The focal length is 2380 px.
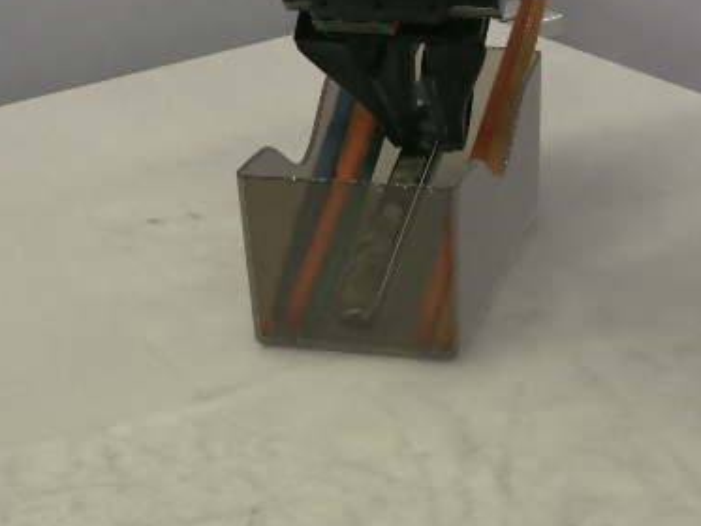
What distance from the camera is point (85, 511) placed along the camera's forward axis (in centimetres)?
74.8

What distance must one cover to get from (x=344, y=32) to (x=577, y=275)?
13.5 centimetres

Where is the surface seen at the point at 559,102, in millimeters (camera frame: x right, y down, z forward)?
(95, -73, 1086)

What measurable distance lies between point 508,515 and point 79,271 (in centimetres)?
25.4

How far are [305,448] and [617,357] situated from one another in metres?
0.125

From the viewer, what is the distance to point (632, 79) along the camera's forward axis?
1112mm

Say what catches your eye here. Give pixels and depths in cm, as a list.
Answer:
- dark knife (333, 141): 91.1 cm
- orange chopstick (493, 115): 91.4 cm

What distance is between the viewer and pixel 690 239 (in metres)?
0.934

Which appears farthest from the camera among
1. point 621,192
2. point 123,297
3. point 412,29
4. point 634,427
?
point 621,192

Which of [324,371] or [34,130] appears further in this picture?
[34,130]

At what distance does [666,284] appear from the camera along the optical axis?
894 millimetres

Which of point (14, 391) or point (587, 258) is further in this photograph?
point (587, 258)

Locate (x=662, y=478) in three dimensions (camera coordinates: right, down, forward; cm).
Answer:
(9.9, 6.8, 75.6)

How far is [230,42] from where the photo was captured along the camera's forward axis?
1.195 metres

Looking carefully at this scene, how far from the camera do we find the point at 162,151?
104.4 centimetres

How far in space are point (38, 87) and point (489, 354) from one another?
374 mm

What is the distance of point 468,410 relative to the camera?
0.804 metres

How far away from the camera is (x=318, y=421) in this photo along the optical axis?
80.0 cm
